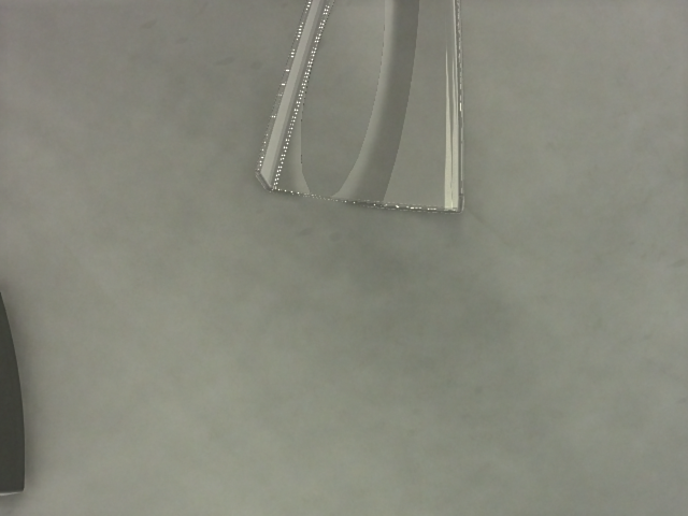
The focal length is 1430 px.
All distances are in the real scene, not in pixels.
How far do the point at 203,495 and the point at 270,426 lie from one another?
3.6cm

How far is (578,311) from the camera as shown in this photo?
533 mm

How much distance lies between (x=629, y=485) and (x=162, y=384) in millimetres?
177

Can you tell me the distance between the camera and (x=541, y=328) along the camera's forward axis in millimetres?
533

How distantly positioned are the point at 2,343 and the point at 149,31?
0.130m

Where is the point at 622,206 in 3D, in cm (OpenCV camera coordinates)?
(10.5, -1.9, 53.6)

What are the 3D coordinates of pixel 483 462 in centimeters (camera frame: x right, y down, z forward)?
(5.2, 7.6, 53.0)

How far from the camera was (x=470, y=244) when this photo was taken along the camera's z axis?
0.536 meters

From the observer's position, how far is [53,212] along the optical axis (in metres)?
0.541

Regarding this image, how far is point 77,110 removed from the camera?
21.39 inches

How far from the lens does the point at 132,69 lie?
0.544 meters

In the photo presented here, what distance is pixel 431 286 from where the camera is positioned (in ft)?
1.756

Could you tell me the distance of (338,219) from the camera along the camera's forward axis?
21.18 inches

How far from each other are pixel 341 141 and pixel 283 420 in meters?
0.107
